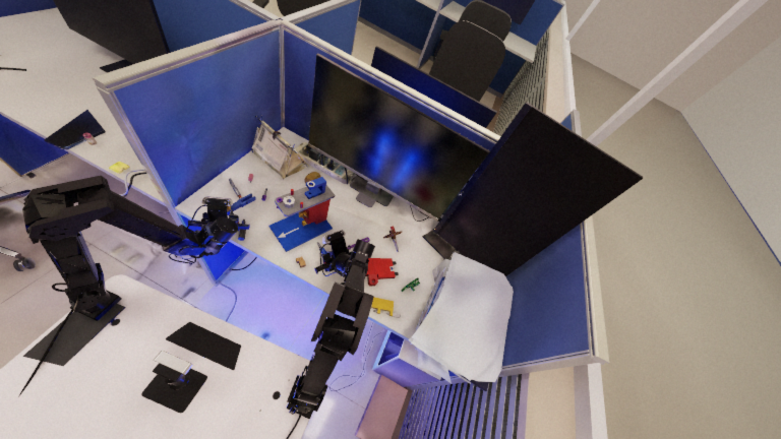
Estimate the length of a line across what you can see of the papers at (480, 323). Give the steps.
Physical size ≈ 25.6 cm
Edges: (436, 300), (505, 337)
Apparent size = √((505 - 436)² + (337 - 300)²) = 78 px
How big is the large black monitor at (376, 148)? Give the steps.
Physical size ≈ 60.9 cm
Edges: (311, 111), (456, 195)
Apparent size = √((456 - 311)² + (195 - 111)²) = 168 px
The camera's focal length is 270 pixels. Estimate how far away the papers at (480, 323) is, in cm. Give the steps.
Distance = focal length · physical size / apparent size = 270 · 25.6 / 78 = 88.6 cm
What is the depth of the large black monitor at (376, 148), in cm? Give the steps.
Distance = focal length · physical size / apparent size = 270 · 60.9 / 168 = 97.9 cm
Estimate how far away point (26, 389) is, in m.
0.600
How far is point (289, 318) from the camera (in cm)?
152.5
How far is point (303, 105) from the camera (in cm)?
117.3
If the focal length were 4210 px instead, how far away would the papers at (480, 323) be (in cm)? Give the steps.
Distance = focal length · physical size / apparent size = 4210 · 25.6 / 78 = 1381.7 cm
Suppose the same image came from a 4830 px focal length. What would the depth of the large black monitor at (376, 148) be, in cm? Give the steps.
Distance = focal length · physical size / apparent size = 4830 · 60.9 / 168 = 1750.9 cm
